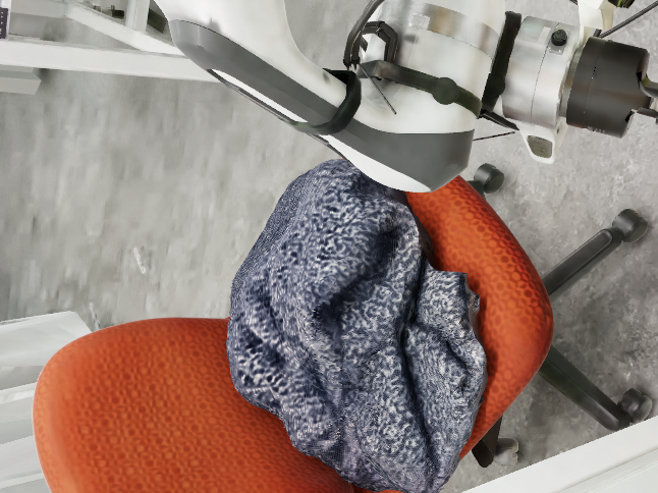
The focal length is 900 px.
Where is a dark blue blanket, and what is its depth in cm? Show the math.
Pixel: (396, 413)
Edge pixels: (300, 451), (426, 230)
Apparent span = sqrt((426 - 300)**2 + (451 - 230)**2) = 254 px
True span ~ 39.5 cm
Distance from the camera = focal length * true span / apparent span = 900 * 39.5 / 254 = 140.0 cm
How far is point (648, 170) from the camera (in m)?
1.661
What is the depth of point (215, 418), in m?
1.454
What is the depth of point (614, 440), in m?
0.835
